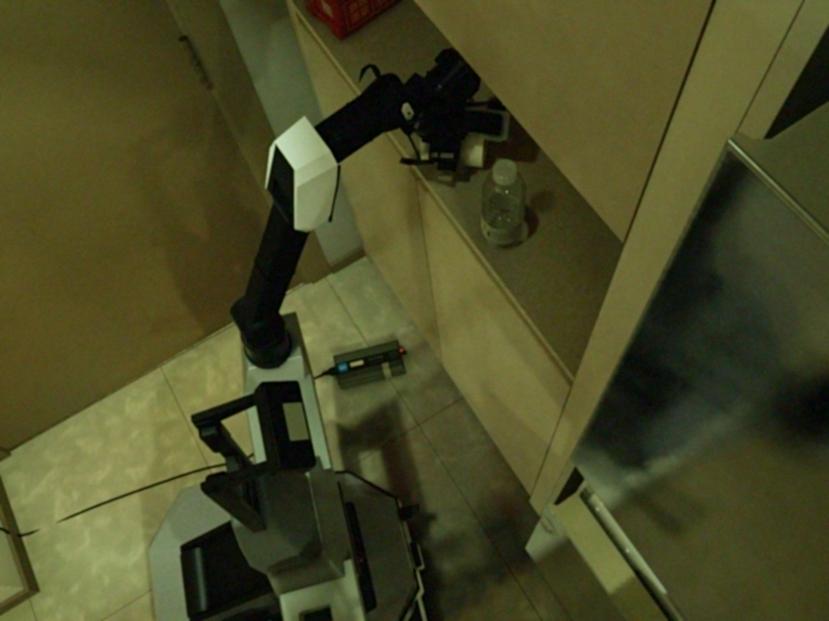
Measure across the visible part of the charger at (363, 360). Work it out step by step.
Actual size ≈ 10.7 cm
Endpoints: (360, 349), (369, 382)
Size in the image = √((369 - 360)² + (382 - 349)²) = 34 px
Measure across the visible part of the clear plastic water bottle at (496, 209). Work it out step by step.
Actual size ≈ 6.4 cm
Endpoints: (481, 209), (524, 210)
Size in the image = √((524 - 481)² + (210 - 209)²) = 43 px
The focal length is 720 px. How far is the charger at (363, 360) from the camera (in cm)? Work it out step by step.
Distance = focal length · actual size / size in the image = 720 · 10.7 / 34 = 226.6 cm
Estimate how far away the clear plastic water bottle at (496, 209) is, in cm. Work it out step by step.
Distance = focal length · actual size / size in the image = 720 · 6.4 / 43 = 107.2 cm
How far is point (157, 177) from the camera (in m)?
1.653
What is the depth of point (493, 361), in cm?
148.7
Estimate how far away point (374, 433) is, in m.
2.167
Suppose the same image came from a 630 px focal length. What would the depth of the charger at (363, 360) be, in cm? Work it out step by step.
Distance = focal length · actual size / size in the image = 630 · 10.7 / 34 = 198.3 cm
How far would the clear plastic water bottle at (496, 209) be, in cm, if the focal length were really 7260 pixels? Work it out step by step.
Distance = focal length · actual size / size in the image = 7260 · 6.4 / 43 = 1080.6 cm
